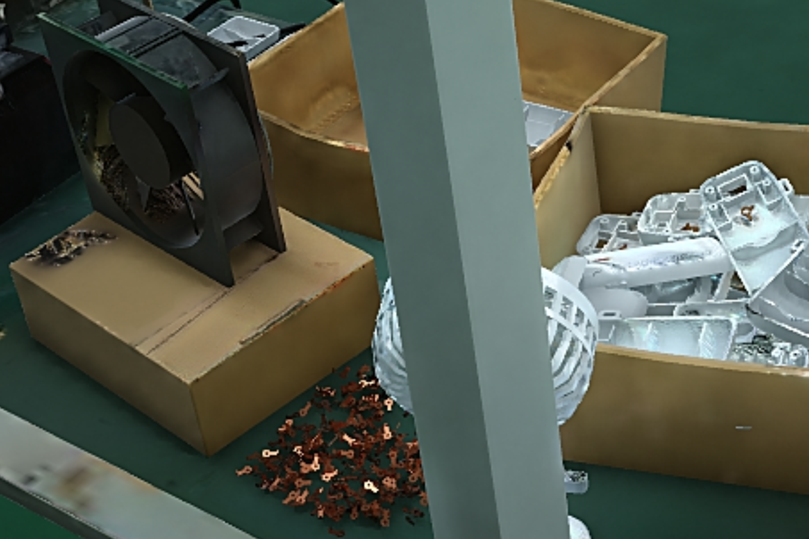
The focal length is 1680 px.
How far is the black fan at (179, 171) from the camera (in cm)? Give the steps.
Physical size: about 14.7 cm
Edges: (131, 0), (210, 278)
Size in the image = sqrt((210 - 131)^2 + (278 - 0)^2) = 289 px
Distance = focal length * physical size / size in the image = 1680 * 14.7 / 289 = 85.5 cm
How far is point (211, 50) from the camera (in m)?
0.817
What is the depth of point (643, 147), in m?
0.932
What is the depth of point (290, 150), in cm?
96.0
